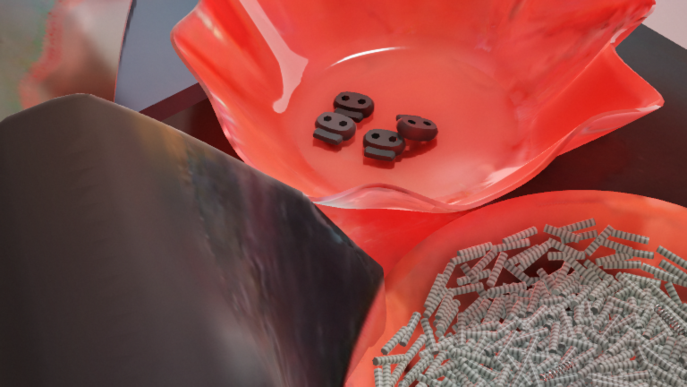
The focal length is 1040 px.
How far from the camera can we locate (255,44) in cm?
54.3

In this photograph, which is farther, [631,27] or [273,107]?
[273,107]

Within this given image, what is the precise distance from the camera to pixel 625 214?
0.459 m

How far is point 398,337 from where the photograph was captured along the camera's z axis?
16.61 inches

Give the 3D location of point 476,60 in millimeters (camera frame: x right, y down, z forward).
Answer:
(73, -73, 568)

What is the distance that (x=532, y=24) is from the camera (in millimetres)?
547

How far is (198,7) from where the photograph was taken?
1.668 ft

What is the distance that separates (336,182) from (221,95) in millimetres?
72

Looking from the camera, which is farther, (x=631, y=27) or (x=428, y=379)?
(x=631, y=27)

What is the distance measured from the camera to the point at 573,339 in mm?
428

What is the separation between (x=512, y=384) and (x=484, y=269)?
6.0 cm

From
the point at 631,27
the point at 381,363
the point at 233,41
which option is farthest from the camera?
the point at 233,41

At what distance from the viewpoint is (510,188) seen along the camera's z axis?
421mm

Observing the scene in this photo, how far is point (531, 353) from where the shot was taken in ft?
1.393

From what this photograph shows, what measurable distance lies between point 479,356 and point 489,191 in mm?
82

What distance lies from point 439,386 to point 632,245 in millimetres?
112

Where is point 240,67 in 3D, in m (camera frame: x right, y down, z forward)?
(-0.052, -0.064, 0.526)
